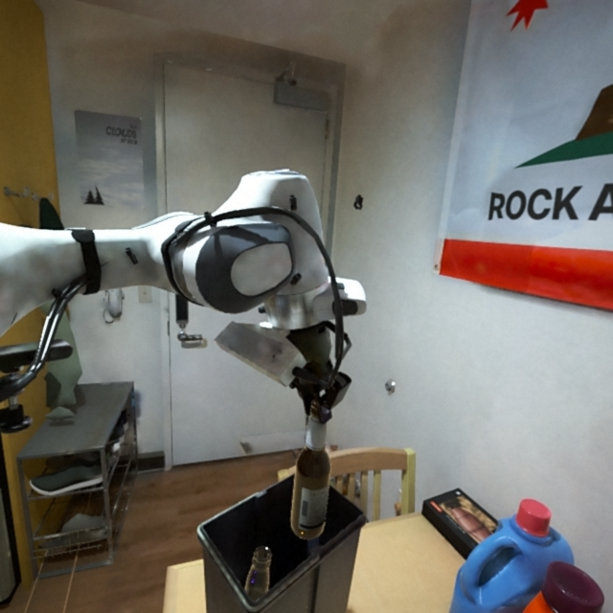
For the glass bottle near (307,511), the width is 54 mm.
Of the shoe near (59,480) and the glass bottle near (307,511), the more distant from the viewpoint is the shoe.
